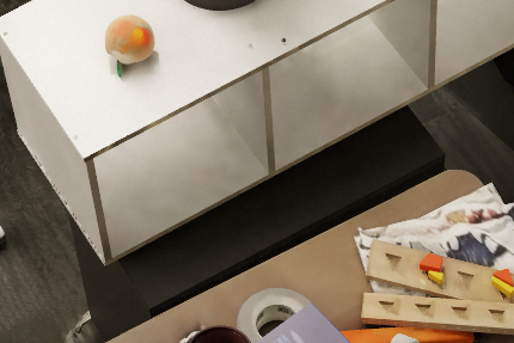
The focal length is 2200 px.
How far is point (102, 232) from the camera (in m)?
3.37
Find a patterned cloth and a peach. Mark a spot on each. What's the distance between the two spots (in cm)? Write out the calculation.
Patterned cloth: at (451, 234), depth ≈ 313.2 cm
Peach: at (138, 35), depth ≈ 322.8 cm
Gap in the image plane ≈ 52.6 cm
Depth gap = 322.8 - 313.2 = 9.6 cm
Distance = √(gap in the image plane² + depth gap²) = √(52.6² + 9.6²) = 53.5 cm
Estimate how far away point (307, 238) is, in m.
3.48
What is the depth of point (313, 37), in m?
3.27
